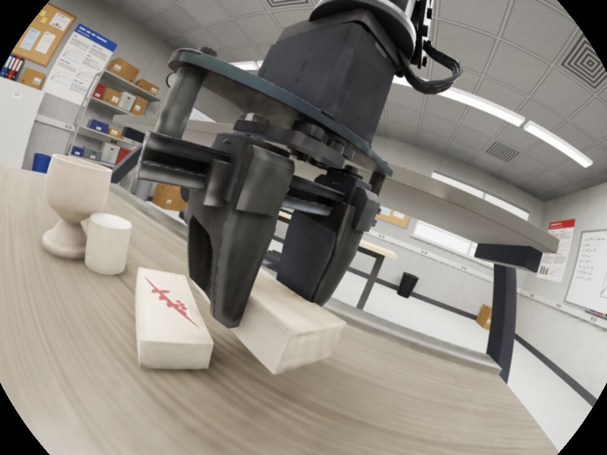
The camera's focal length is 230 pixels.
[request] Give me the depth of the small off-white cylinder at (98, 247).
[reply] 10 centimetres
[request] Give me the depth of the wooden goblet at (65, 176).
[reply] 8 centimetres
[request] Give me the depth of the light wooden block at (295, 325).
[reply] 6 centimetres
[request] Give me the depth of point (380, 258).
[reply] 178 centimetres
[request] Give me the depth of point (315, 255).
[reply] 8 centimetres
